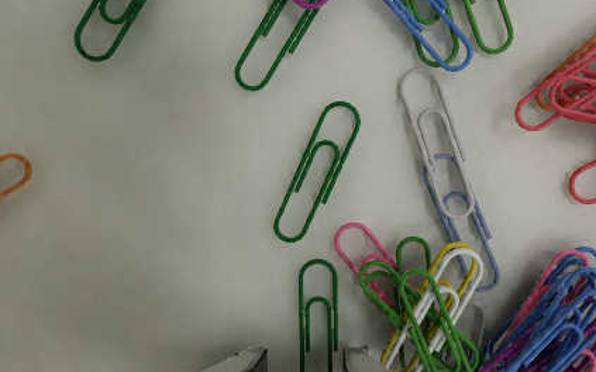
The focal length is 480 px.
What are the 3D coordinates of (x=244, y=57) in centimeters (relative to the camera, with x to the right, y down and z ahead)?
(-1.0, -2.5, 9.3)

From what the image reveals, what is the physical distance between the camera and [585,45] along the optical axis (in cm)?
8.7

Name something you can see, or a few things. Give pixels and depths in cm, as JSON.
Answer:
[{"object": "dark green paper clip", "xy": [334, 320], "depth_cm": 10.2}]

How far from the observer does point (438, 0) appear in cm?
8.6

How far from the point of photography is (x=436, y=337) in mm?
91

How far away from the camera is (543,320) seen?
8.9 cm

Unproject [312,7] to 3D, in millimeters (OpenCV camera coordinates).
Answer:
(3, -33, 87)

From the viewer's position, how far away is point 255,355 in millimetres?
91

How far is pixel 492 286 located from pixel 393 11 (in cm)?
5.9

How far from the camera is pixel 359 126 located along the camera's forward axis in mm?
94

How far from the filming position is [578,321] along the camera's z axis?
89 mm

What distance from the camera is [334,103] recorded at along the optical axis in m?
0.093
